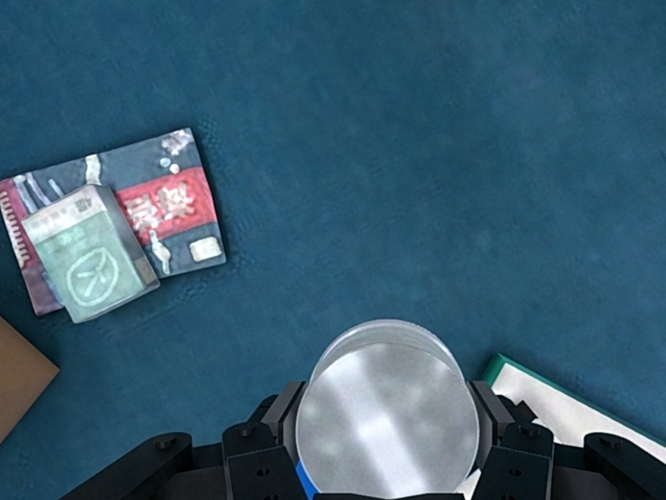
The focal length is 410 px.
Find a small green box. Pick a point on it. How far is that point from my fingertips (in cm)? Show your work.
Where the fingertips would meet: at (387, 409), depth ~ 15.0 cm
Small green box: at (114, 273), depth ~ 26.7 cm
Forward = object depth - fingertip depth = 26.7 - 15.0 = 11.7 cm
Right of the fingertips ~ -17.8 cm
Down from the fingertips ~ -4.6 cm
Distance = sqrt(forward**2 + right**2 + down**2) = sqrt(11.7**2 + (-17.8)**2 + (-4.6)**2) = 21.8 cm
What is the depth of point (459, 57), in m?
0.291
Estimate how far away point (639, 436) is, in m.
0.279
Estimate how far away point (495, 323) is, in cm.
30.2
